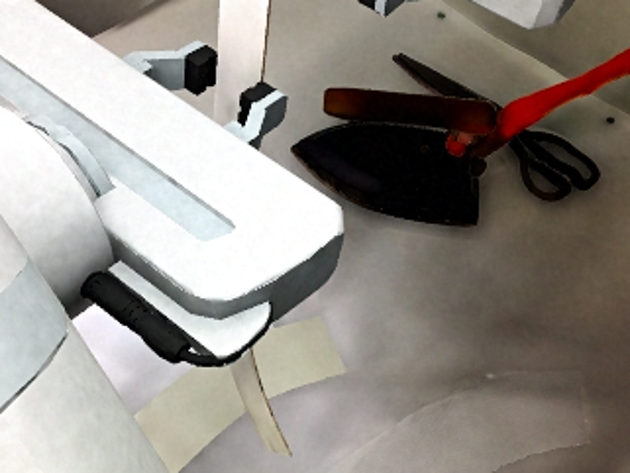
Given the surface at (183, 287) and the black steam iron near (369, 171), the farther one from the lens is the black steam iron near (369, 171).
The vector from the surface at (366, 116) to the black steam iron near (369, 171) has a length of 6.7 centimeters.
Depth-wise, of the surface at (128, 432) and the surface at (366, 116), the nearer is the surface at (128, 432).
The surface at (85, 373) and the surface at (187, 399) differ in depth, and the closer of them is the surface at (85, 373).
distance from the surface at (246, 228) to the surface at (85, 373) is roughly 11.4 centimeters
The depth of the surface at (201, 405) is 68.5 centimeters.
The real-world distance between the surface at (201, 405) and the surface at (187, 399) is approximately 1.3 centimeters.
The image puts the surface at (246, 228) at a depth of 29.4 centimeters.
